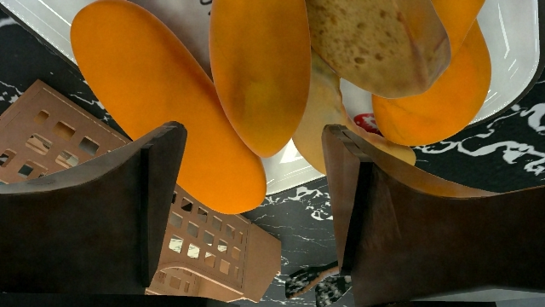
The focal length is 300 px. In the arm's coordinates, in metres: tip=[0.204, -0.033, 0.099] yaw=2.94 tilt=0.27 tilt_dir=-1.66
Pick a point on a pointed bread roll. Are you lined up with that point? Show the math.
Pointed bread roll: at (249, 48)
Where the gripper would land: (257, 95)
Error right in the picture ≈ -0.003 m
Error up in the picture ≈ 0.023 m
Picture right, in the arm's axes = (cos(yaw), sin(yaw)) = (cos(2.94), sin(2.94)) = (-0.980, 0.200)
Picture up, in the arm's axes = (-sin(yaw), cos(yaw)) = (-0.200, -0.980)
Move = error right * picture right + error up * picture up = -0.003 * (-0.980, 0.200) + 0.023 * (-0.200, -0.980) = (-0.002, -0.023) m
Target = tip + move = (0.204, -0.033) + (-0.002, -0.023) = (0.202, -0.056) m
Length of the move = sqrt((-0.002)^2 + (-0.023)^2) = 0.023 m
Lined up (within 0.02 m)? 0.023 >= 0.02, so no
